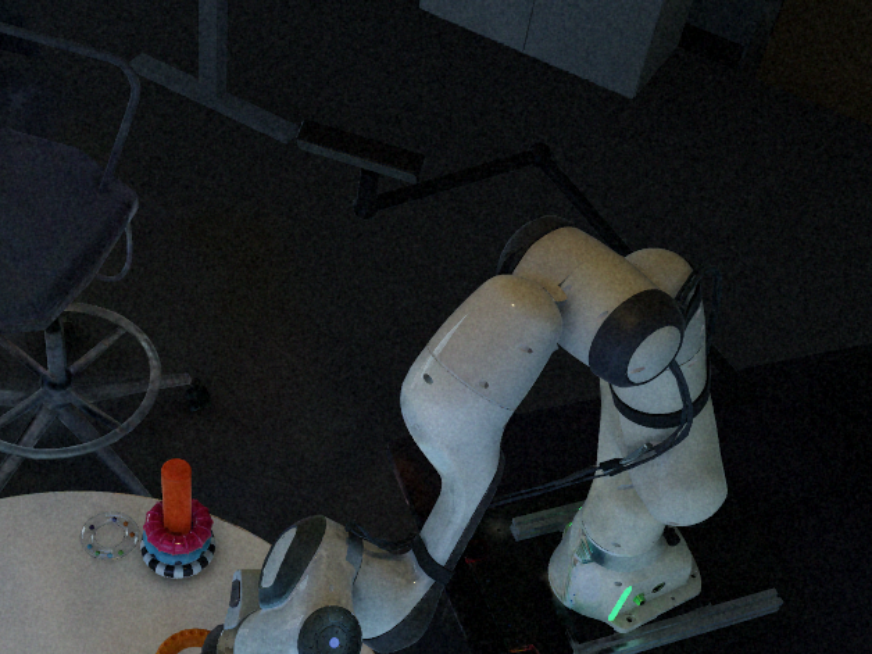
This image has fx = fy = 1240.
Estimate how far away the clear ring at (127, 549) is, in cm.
176.5
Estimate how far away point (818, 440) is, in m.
2.084
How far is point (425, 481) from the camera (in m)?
1.918
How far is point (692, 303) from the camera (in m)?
1.302
